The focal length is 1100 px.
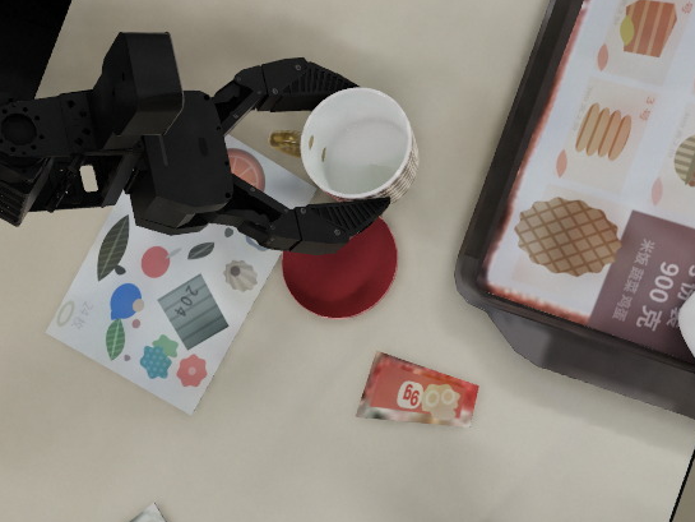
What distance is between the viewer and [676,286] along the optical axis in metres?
0.793

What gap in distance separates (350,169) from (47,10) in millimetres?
664

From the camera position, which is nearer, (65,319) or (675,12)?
(675,12)

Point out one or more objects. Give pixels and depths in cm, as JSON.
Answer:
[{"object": "white brown patterned mug", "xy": [355, 135], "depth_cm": 83.9}, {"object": "dark gray serving tray", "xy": [580, 345], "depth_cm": 78.2}]

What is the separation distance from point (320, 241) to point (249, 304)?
5.11 inches

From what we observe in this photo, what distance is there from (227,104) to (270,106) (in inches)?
1.42

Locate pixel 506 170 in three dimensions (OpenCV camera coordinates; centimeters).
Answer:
(11.8, -6.7, 83.5)

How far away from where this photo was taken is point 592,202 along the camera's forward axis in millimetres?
817

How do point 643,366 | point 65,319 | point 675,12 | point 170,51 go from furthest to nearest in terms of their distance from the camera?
point 65,319 > point 675,12 > point 643,366 > point 170,51

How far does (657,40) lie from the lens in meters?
0.831

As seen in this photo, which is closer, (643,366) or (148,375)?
(643,366)

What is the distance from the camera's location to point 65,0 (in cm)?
135.7

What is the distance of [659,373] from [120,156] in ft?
1.288

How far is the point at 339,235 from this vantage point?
0.760 m

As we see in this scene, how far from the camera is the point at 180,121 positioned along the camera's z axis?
720 millimetres

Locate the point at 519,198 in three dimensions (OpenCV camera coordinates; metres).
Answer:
(0.127, -0.046, 0.829)

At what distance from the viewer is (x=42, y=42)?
4.665 ft

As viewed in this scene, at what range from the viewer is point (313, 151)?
0.811m
